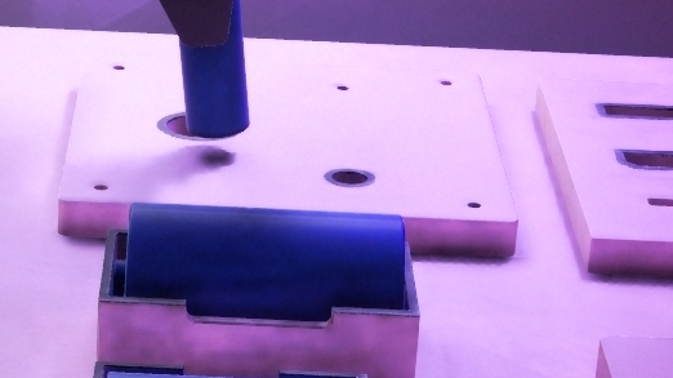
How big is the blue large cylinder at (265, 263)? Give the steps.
Real size: about 5.8 cm
Endpoints: (126, 257), (406, 270)
Size in pixels = sqrt((406 - 126)^2 + (270 - 257)^2) = 280 px
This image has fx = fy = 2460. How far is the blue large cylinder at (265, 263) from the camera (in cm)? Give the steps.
Depth = focal length * real size / size in pixels = 2460 * 5.8 / 280 = 51.0 cm
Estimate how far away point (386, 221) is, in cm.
51.5
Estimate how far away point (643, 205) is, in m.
0.597
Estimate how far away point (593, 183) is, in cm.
60.9
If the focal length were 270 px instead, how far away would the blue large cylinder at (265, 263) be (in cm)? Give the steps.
Depth = focal length * real size / size in pixels = 270 * 5.8 / 280 = 5.6 cm
